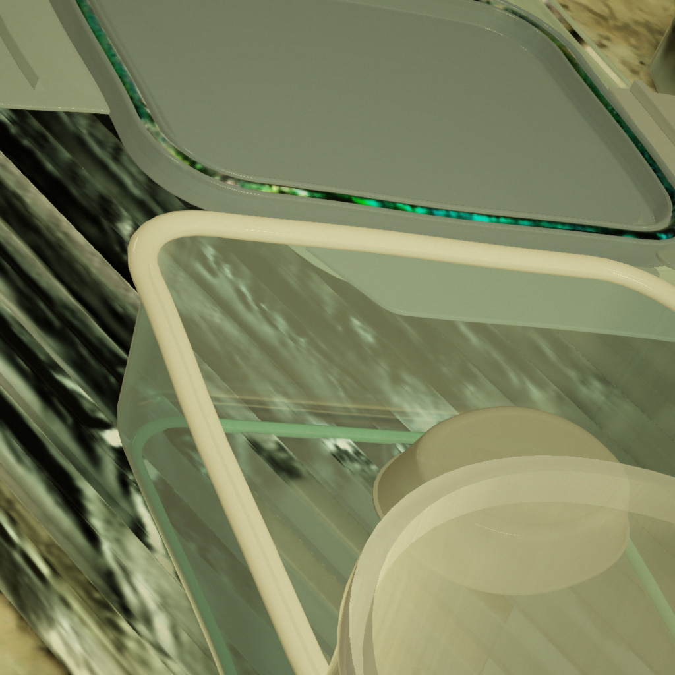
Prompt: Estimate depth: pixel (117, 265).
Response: The camera is separated from pixel (117, 265) by 66.6cm.

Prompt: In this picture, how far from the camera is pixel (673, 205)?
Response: Along the camera's viewing axis, pixel (673, 205) is 75.3cm out.

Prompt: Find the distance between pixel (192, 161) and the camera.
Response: Pixel (192, 161) is at a depth of 66.8cm.

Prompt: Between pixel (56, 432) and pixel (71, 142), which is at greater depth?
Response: From the camera's viewpoint, the farther of pixel (56, 432) and pixel (71, 142) is pixel (71, 142).

